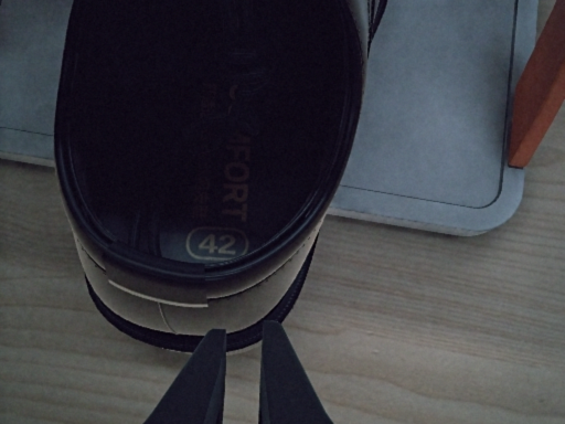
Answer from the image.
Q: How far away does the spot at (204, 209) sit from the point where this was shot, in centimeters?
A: approx. 19 centimeters
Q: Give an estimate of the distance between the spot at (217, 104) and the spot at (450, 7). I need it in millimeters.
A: approx. 124 millimeters
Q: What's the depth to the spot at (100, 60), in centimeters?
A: approx. 18 centimeters
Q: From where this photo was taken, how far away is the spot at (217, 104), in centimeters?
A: approx. 21 centimeters
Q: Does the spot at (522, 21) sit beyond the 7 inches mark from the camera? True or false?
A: true
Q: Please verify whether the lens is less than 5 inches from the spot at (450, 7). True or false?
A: false
